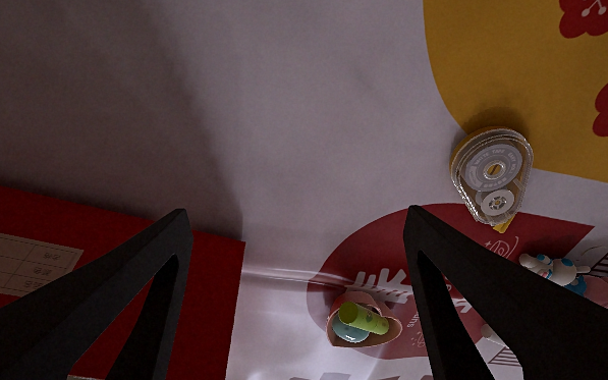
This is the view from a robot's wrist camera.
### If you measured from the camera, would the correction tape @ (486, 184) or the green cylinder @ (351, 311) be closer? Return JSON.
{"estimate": "correction tape"}

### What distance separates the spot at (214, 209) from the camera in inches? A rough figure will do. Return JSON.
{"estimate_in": 10}

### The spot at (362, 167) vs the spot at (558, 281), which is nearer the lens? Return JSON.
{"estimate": "spot at (362, 167)"}

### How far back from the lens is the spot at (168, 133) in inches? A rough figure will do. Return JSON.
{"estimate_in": 8}

